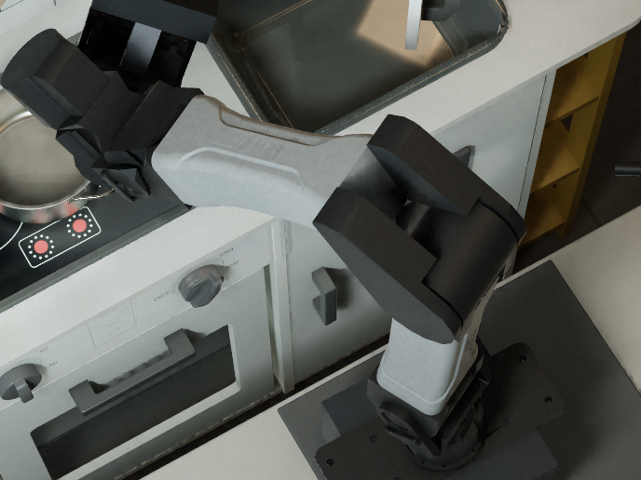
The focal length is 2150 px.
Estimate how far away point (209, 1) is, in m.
1.60
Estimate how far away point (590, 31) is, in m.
1.85
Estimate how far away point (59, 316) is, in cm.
180.2
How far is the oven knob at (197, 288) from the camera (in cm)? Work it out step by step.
Real span ≈ 4.0 cm
Edges: (183, 298), (221, 273)
Span in pixels = √((221 - 183)² + (298 - 273)²) = 45 px
Depth = focal length × real span / span in pixels = 2150 × 4.0 / 45 = 191.1 cm
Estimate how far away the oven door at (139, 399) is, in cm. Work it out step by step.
Real span ≈ 29.6 cm
Edges: (1, 474), (269, 329)
Span in pixels = √((269 - 1)² + (474 - 329)²) = 305 px
Depth = focal length × real span / span in pixels = 2150 × 29.6 / 305 = 208.7 cm
